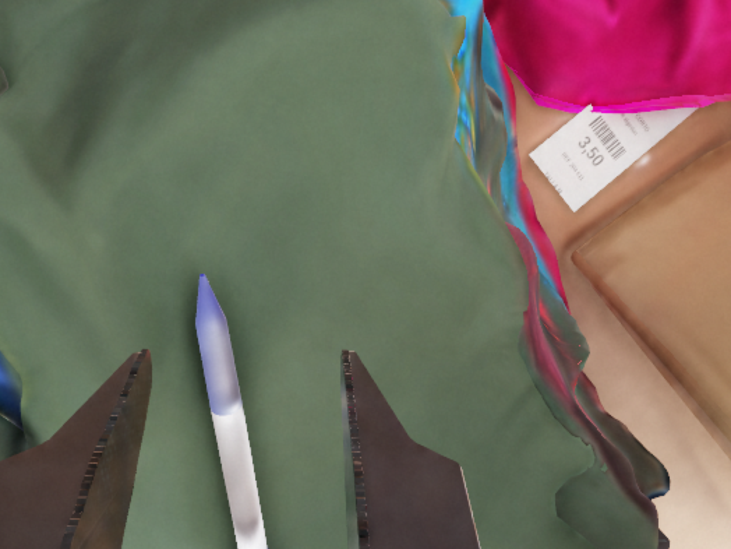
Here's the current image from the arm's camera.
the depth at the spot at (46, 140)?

23.7 cm

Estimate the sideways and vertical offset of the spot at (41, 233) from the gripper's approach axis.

left by 6.5 cm; down by 2.6 cm

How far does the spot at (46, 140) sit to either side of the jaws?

left by 6.6 cm

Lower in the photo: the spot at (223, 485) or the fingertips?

the spot at (223, 485)

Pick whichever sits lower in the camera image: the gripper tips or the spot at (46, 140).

the gripper tips

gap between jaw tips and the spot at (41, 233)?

11.8 cm

